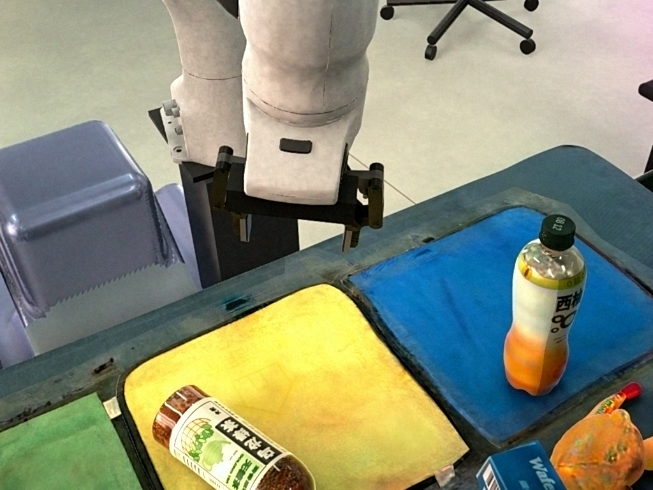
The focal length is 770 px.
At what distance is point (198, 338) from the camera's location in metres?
0.87

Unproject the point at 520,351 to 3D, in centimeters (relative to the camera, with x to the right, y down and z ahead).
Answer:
(19.5, 10.6, 77.1)

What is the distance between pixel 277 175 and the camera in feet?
1.66

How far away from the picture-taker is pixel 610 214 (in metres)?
1.03

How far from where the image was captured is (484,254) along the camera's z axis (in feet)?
3.17

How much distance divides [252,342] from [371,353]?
13.4cm

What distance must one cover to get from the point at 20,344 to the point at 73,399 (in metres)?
0.58

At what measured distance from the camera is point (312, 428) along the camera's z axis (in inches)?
30.81

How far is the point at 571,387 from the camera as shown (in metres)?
0.81

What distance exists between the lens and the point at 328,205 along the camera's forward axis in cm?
53.2

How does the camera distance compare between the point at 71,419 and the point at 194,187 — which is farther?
the point at 194,187

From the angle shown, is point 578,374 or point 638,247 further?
point 638,247

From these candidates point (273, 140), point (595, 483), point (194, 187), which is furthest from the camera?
point (194, 187)

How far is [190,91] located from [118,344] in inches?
14.95

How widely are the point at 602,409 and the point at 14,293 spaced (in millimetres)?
800

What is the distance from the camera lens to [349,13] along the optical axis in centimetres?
45.0

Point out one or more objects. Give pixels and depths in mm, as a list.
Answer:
- orange drink bottle (535, 358): 764 mm
- brown bottle (256, 457): 686 mm

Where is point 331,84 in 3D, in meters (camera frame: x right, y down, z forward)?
(0.003, -0.104, 0.496)
